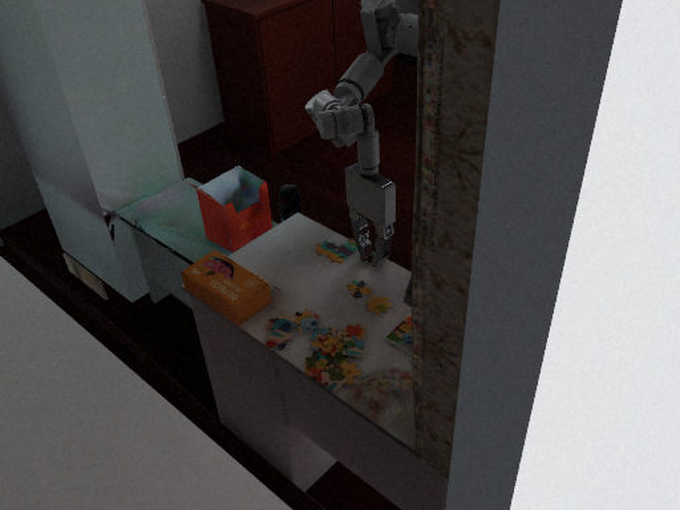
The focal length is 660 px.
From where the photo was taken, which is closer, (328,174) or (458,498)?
(458,498)

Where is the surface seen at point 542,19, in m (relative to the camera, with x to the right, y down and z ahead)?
(0.203, -0.236, 0.663)

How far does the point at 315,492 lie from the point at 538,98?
1.721m

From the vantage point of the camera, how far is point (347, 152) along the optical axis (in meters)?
3.794

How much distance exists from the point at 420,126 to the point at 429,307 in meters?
0.331

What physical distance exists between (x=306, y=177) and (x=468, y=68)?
280.0cm

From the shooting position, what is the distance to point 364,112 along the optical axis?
1.590 meters

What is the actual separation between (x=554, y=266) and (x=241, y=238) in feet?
5.541

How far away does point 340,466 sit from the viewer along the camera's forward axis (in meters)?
2.197

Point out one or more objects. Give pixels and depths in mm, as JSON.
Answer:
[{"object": "orange puzzle box", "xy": [229, 298], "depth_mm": 1705}, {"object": "clear plastic bag", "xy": [392, 397], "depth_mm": 1476}, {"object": "open orange carton", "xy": [233, 223], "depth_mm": 2318}]

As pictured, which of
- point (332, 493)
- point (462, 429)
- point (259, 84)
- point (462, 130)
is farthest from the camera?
point (259, 84)

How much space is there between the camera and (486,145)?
789mm

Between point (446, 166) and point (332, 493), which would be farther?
point (332, 493)

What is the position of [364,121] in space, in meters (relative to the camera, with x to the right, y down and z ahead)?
(0.059, -0.320, 1.587)

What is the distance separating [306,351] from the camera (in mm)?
1638

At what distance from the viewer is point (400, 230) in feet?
10.477

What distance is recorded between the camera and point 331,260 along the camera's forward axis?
6.246 ft

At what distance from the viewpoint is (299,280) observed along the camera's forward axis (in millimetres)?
1846
